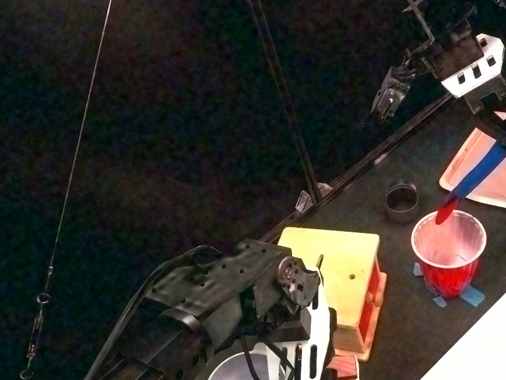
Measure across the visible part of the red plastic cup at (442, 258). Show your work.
Physical size: about 8.0 cm
Opposite edges: (417, 259), (479, 258)
Size in the image = sqrt((479 - 417)^2 + (259 - 258)^2) = 62 px
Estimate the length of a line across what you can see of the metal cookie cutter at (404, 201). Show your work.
Physical size: about 5.6 cm
Opposite edges: (385, 203), (418, 201)
Size in the image = sqrt((418 - 385)^2 + (203 - 201)^2) = 33 px
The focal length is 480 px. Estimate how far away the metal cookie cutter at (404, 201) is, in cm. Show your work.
Depth = focal length * physical size / size in the image = 480 * 5.6 / 33 = 81.5 cm
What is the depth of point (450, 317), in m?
0.705
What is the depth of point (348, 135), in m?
0.885
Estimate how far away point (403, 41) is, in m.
0.848
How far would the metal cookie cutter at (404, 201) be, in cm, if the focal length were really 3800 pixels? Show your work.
Depth = focal length * physical size / size in the image = 3800 * 5.6 / 33 = 644.8 cm
